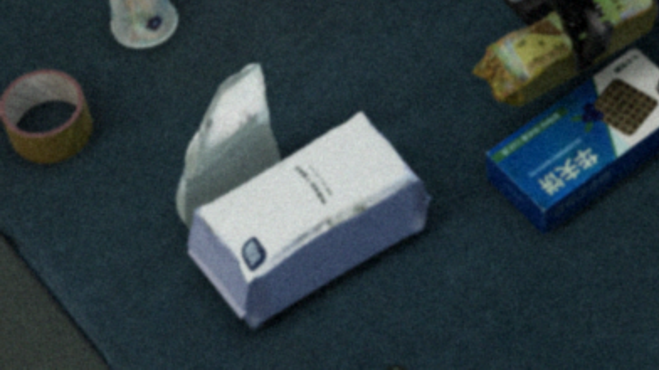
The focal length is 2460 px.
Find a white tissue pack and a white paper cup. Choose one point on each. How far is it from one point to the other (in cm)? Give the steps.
White tissue pack: pixel (338, 214), depth: about 248.9 cm
White paper cup: pixel (147, 26), depth: about 272.5 cm
Difference across the image: about 30.2 cm
Depth difference = 272.5 - 248.9 = 23.6 cm
Total distance = sqrt(difference across the image^2 + depth difference^2) = sqrt(30.2^2 + 23.6^2) = 38.3 cm
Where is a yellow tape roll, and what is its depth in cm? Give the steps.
Position in the image: (47, 83)
Opposite edges: (30, 72), (62, 160)
Size in the image = sqrt((62 - 30)^2 + (160 - 72)^2) = 94 px
Physical size: about 10.2 cm
Depth = focal length * physical size / size in the image = 2460 * 10.2 / 94 = 266.9 cm
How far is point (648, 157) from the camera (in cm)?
264.1
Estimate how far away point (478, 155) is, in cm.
265.3
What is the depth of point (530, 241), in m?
2.59
